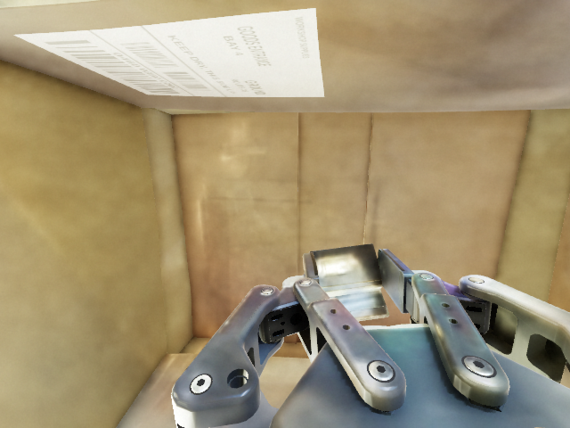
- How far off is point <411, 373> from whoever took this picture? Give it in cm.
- Roughly 7.0 cm
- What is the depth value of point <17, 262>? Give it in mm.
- Roughly 173 mm
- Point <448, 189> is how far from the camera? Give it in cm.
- Roughly 33.1 cm
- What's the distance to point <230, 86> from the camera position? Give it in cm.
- Roughly 18.6 cm
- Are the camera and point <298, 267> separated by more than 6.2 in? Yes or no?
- Yes
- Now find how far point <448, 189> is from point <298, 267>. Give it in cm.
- Roughly 23.1 cm
